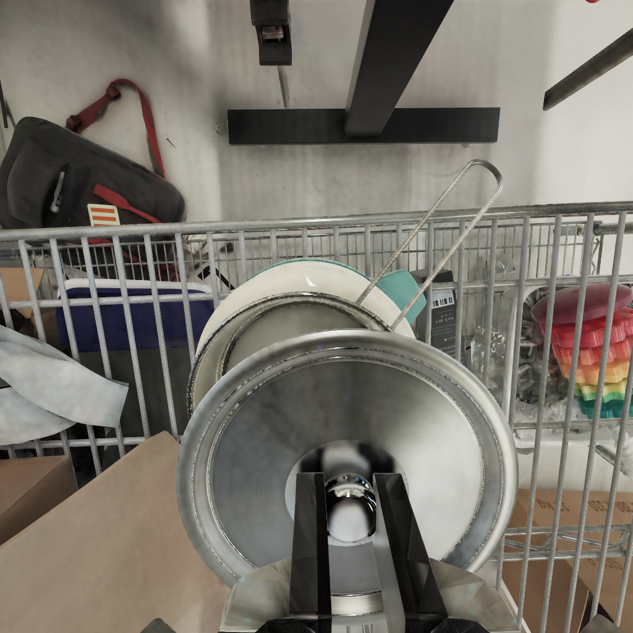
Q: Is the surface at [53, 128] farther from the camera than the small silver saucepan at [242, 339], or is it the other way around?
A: surface at [53, 128]
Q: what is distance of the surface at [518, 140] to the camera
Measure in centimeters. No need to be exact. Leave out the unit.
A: 86
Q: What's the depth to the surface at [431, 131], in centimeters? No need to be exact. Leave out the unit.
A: 79
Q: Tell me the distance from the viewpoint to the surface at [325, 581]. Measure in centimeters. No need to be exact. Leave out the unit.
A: 6
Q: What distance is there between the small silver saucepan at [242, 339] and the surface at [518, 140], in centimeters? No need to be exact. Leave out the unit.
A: 99
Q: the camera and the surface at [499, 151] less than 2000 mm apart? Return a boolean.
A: true
